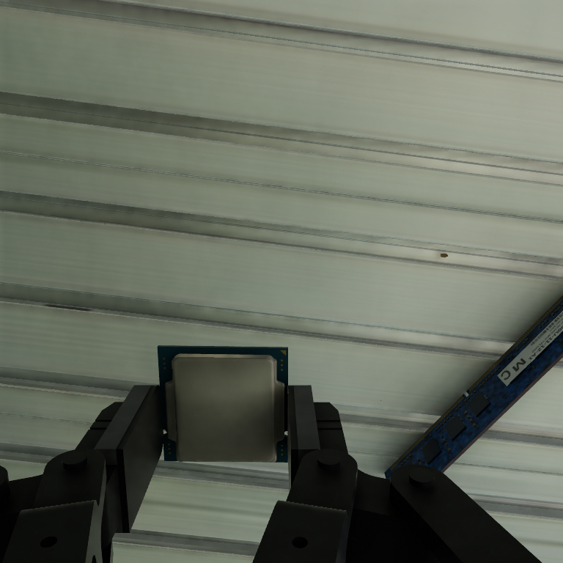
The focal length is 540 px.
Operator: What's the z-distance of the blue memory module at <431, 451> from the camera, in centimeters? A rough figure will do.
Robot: Maybe 24 centimeters.
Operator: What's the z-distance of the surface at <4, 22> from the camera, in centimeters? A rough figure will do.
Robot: Maybe 21 centimeters.
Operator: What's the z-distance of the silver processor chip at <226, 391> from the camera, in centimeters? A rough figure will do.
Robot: Maybe 15 centimeters.
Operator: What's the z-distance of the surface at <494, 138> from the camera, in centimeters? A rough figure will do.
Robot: Maybe 22 centimeters.
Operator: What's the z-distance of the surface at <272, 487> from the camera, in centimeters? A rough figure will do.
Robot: Maybe 26 centimeters.
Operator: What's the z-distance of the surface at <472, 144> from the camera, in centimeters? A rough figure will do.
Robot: Maybe 22 centimeters.
